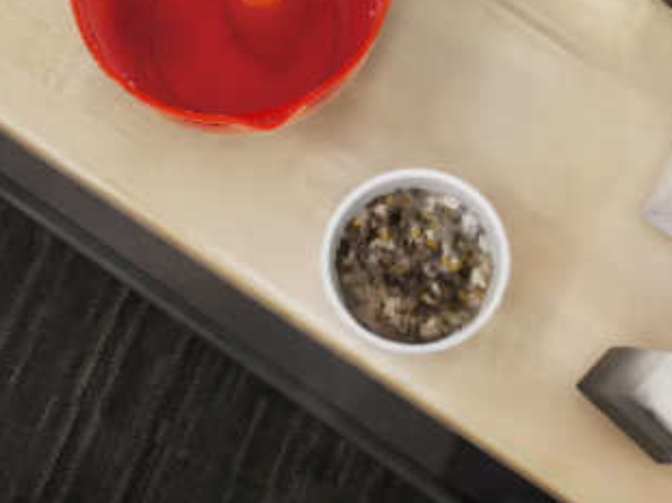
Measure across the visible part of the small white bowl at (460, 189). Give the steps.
True size ~ 8.0 cm
Edges: (321, 263), (508, 263)
Size in the image = 508 - 321 = 187 px
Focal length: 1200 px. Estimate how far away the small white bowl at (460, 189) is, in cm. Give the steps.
Depth = focal length * true size / size in the image = 1200 * 8.0 / 187 = 51.3 cm
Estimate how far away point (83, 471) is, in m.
1.522
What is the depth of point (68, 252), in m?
1.559
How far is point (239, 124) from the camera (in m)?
0.492
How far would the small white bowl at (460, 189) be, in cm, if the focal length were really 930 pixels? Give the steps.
Depth = focal length * true size / size in the image = 930 * 8.0 / 187 = 39.8 cm
